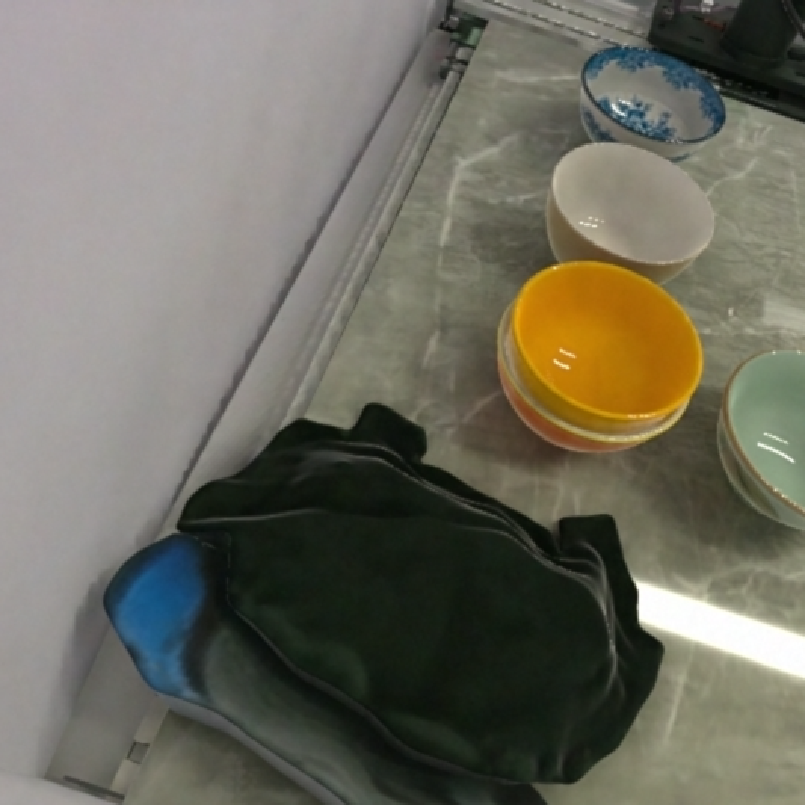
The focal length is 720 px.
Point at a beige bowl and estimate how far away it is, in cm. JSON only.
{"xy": [641, 215], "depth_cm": 54.1}
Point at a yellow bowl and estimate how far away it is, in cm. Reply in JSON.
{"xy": [607, 379], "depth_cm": 45.3}
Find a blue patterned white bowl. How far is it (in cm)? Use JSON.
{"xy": [633, 80], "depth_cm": 61.4}
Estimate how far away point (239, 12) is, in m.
0.289
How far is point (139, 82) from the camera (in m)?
0.230
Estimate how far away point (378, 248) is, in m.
0.530
